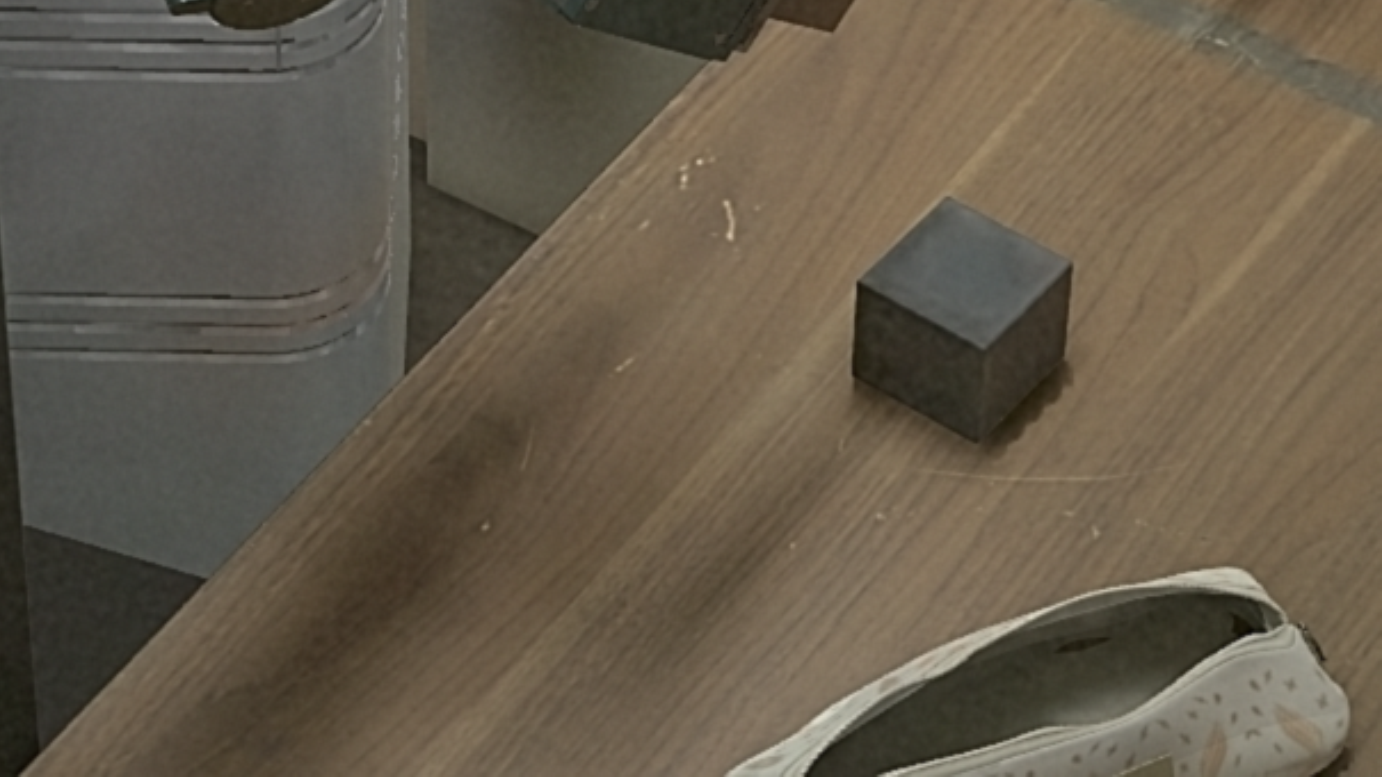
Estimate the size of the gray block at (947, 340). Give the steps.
Actual size ≈ 7.2 cm
Endpoints: (911, 408), (1009, 228)
Size in the image = sqrt((1009 - 911)^2 + (408 - 228)^2) = 205 px
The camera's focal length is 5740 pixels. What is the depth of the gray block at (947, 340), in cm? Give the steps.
Depth = focal length * actual size / size in the image = 5740 * 7.2 / 205 = 201.6 cm
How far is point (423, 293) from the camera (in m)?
3.291
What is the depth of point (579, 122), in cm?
324.5
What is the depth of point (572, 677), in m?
1.926
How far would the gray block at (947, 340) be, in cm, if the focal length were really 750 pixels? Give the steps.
Depth = focal length * actual size / size in the image = 750 * 7.2 / 205 = 26.3 cm
